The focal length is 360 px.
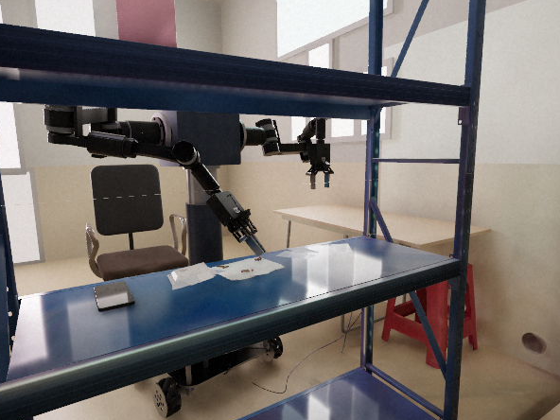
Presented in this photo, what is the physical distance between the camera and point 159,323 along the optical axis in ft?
2.26

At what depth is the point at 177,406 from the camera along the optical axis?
142.1cm

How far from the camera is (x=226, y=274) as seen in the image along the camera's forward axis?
0.96 metres

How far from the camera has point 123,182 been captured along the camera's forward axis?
236.3 centimetres

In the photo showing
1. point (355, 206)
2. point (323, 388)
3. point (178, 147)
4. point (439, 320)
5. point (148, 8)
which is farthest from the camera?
point (355, 206)

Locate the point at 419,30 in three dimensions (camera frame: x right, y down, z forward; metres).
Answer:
(0.828, -1.064, 2.145)

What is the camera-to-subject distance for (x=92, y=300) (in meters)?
0.81

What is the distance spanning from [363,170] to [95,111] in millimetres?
1903

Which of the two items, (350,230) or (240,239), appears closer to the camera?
(240,239)

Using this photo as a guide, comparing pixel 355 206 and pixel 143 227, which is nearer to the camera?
pixel 143 227

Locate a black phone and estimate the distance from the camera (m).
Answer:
[113,298], 0.795 m

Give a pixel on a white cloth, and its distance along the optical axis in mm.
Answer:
(236,272), 977 mm

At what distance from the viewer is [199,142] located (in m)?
1.46

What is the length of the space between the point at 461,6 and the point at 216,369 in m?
2.20

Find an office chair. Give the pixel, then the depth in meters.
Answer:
[130, 178], 2.385 meters

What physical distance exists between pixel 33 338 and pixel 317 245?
2.810 feet

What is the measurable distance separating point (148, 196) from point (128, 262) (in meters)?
0.55

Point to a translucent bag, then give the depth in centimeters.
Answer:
[180, 271], 93.3 centimeters

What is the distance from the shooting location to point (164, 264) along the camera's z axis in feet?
6.68

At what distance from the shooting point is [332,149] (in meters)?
2.90

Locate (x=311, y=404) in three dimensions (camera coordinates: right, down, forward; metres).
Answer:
(0.112, 0.687, 1.270)
